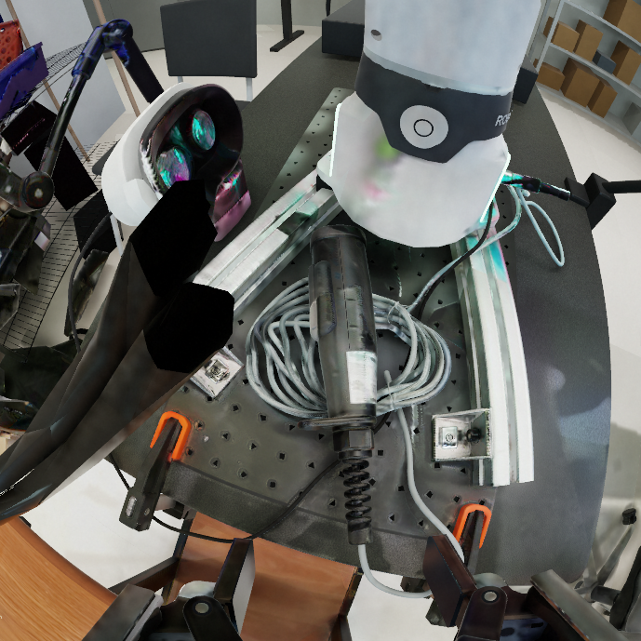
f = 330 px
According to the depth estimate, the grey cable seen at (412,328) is 10.3 inches from the camera.
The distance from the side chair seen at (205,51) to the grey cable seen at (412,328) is 45.3 inches.
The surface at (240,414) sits 10.5 inches from the camera.
